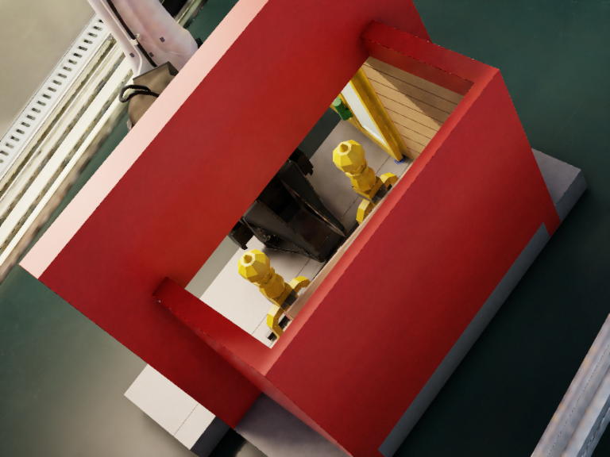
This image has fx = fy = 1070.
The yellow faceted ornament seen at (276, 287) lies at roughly 910mm from the camera.
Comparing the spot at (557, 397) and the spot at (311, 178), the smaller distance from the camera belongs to the spot at (557, 397).
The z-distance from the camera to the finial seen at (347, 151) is 898mm.
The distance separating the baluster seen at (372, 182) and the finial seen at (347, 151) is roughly 49mm.
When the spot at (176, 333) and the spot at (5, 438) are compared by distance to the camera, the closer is the spot at (176, 333).
